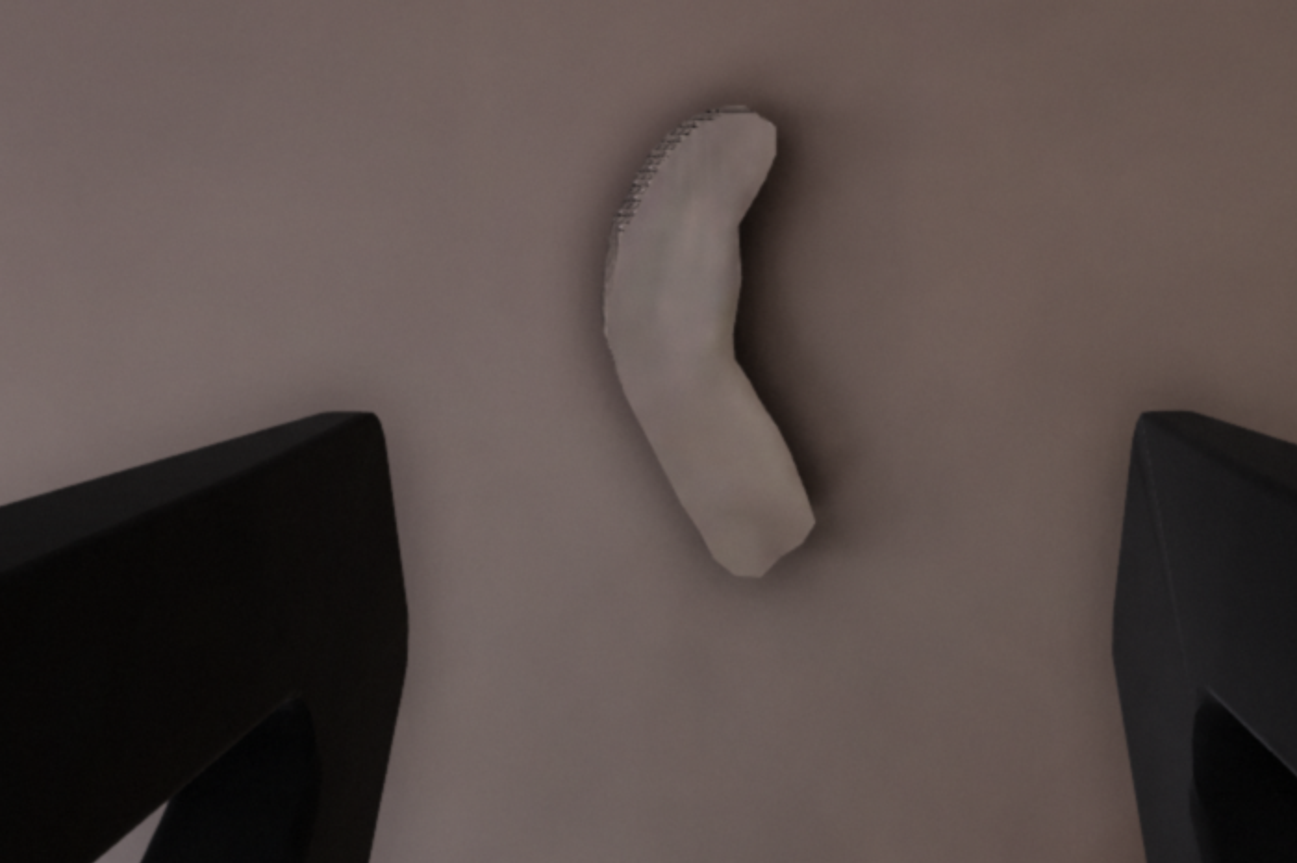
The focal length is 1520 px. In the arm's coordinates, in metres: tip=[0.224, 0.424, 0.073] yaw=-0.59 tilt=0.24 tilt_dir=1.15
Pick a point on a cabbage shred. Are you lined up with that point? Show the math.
Cabbage shred: at (649, 256)
Spot straight below the gripper: (782, 400)
Gap right in the picture ≈ -0.008 m
Gap up in the picture ≈ 0.010 m
Picture right, in the arm's axes = (cos(yaw), sin(yaw)) = (cos(-0.59), sin(-0.59)) = (0.831, -0.556)
Picture up, in the arm's axes = (-sin(yaw), cos(yaw)) = (0.556, 0.831)
Move = gap right × picture right + gap up × picture up = -0.008 × (0.831, -0.556) + 0.010 × (0.556, 0.831) = (-0.001, 0.013) m
Target = tip + move = (0.224, 0.424) + (-0.001, 0.013) = (0.223, 0.437) m
Length of the move = √((-0.001)² + 0.013²) = 0.013 m
Lined up (within 0.02 m)? 0.013 < 0.02, so yes
